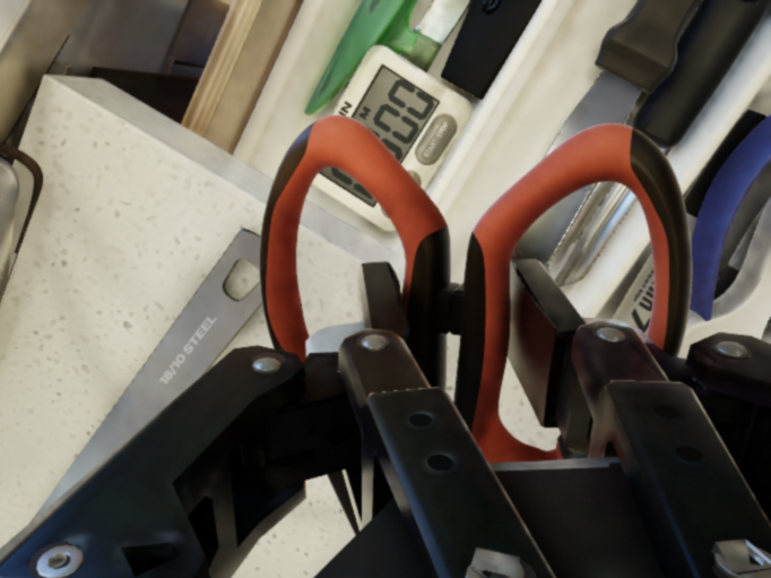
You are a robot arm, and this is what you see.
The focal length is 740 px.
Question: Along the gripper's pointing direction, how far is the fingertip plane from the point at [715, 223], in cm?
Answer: About 15.5 cm.

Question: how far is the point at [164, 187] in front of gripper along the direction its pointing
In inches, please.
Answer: About 4.1 in.

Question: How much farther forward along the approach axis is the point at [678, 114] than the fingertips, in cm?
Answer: About 18.2 cm.

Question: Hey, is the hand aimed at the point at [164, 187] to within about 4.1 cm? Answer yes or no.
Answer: No.

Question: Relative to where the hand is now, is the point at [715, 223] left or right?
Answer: Right.

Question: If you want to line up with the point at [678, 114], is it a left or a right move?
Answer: Right.

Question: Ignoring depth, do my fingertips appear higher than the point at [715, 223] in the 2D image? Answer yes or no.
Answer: No.

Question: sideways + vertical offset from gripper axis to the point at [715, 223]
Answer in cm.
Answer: 15.1 cm right and 3.6 cm down.

